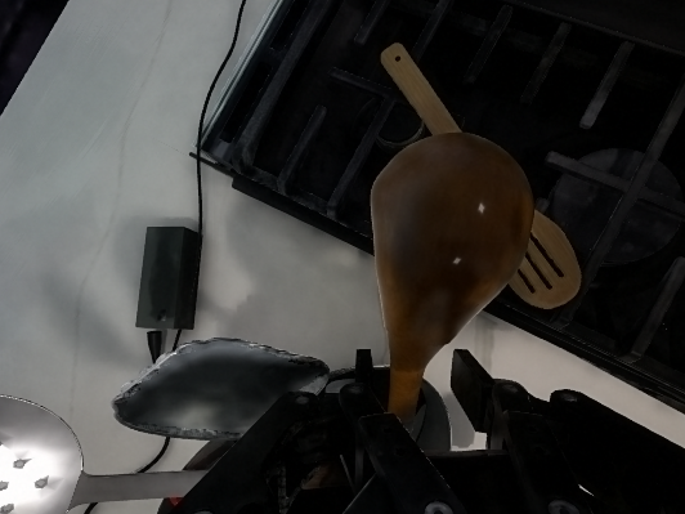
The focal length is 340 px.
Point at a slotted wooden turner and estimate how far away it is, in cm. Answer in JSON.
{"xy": [544, 226], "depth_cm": 29.4}
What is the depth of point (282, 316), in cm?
36.2
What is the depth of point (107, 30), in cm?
44.7
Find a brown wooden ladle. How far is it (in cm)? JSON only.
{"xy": [460, 260], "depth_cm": 12.6}
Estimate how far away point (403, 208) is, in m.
0.132
